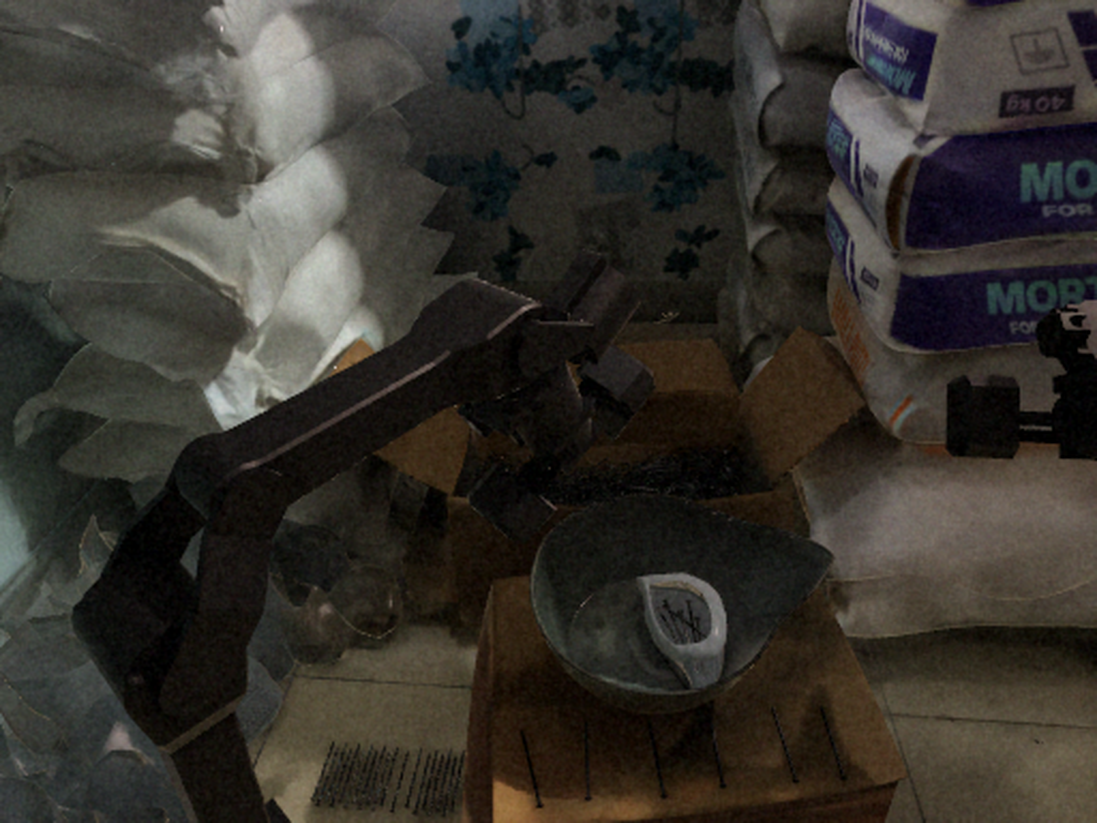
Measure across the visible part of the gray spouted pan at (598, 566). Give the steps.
Physical span ≈ 24.6 cm
Edge pixels: (533, 565), (771, 640)
Span in the image = √((771 - 533)² + (640 - 565)²) = 250 px
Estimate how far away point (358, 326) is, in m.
1.056
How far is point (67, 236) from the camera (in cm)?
79.0
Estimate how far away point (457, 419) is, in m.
1.067
